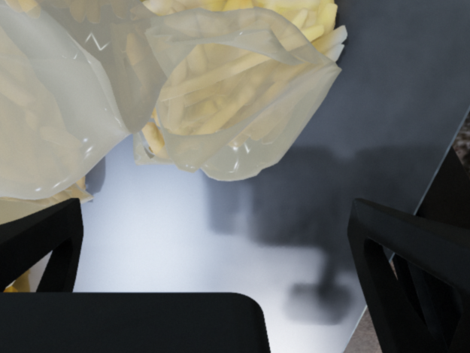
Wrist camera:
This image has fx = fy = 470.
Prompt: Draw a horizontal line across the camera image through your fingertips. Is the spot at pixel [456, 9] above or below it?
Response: above

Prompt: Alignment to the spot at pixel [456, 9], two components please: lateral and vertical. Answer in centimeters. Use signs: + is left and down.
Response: [-11.8, -5.0]

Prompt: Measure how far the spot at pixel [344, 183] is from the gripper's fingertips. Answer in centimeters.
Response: 16.4

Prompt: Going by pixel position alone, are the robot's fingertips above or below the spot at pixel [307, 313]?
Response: above

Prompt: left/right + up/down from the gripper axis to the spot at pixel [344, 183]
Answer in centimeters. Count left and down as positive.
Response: [-8.8, 5.8]

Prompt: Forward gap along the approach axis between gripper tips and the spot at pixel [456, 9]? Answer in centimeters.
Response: 10.1

